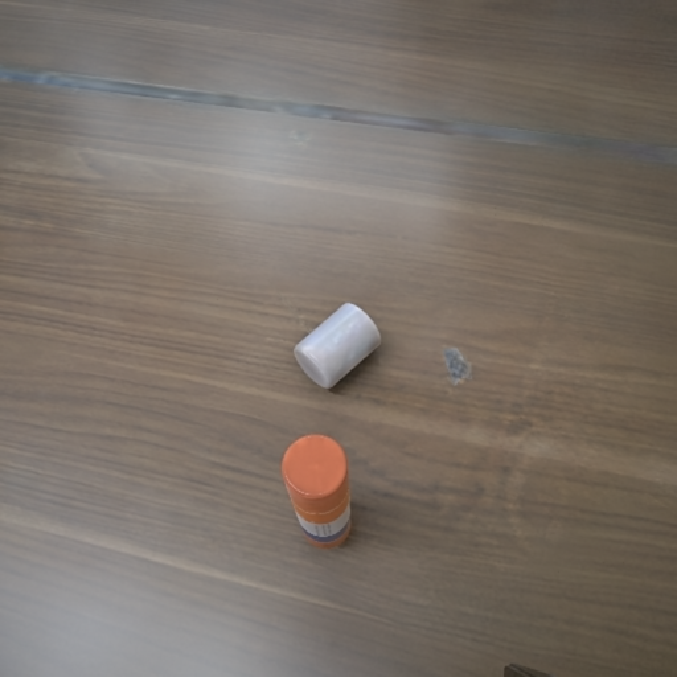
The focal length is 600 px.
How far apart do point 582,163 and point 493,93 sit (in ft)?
0.332

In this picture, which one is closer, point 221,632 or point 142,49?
point 221,632

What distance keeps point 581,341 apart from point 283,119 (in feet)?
0.966

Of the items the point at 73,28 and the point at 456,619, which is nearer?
the point at 456,619

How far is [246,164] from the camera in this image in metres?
0.473

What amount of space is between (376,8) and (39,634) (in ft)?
1.859

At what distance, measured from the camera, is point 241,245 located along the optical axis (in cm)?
43.3

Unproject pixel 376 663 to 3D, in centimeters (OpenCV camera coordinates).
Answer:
(1.9, 16.2, 29.9)

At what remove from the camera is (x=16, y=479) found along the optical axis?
1.153 ft

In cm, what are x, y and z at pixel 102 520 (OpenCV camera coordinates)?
(-13.3, 10.3, 33.8)

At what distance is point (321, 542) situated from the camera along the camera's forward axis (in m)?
0.313

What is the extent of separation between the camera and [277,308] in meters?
0.405

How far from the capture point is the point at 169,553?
1.076ft

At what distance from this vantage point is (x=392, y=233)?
0.434 meters

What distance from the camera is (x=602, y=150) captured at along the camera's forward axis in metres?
0.469

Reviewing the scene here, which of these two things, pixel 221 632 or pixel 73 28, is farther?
pixel 73 28

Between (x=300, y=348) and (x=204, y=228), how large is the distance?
0.479 feet
